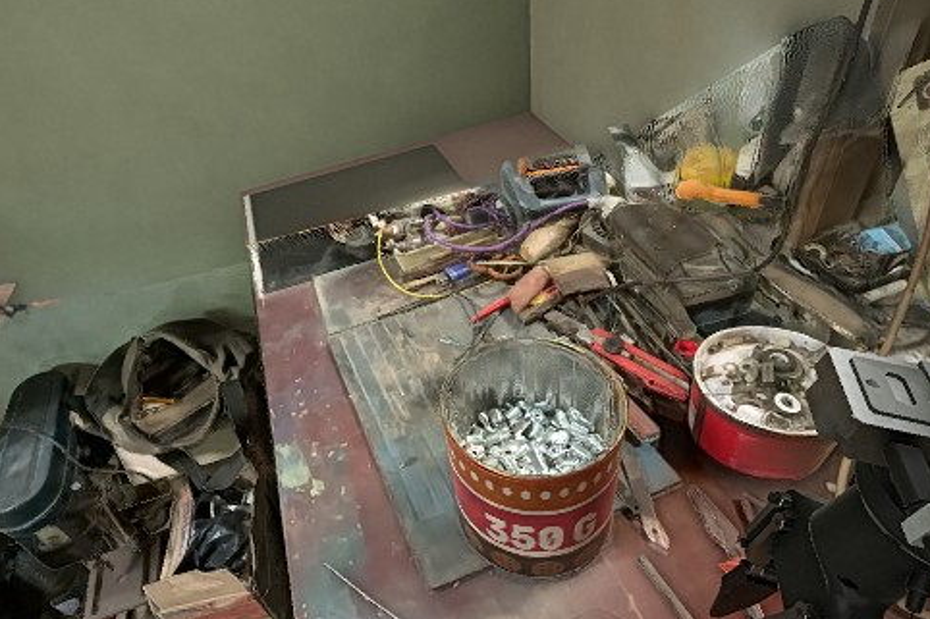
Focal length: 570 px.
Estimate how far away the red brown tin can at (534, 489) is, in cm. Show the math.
Actual size: about 21.3 cm
Opposite edges: (534, 336), (534, 578)
Size in pixels = 578 - 336 = 242 px
Distance = focal length * actual size / size in pixels = 570 * 21.3 / 242 = 50.2 cm
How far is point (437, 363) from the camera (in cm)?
73.3
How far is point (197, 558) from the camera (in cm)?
117.0
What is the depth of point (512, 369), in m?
0.54
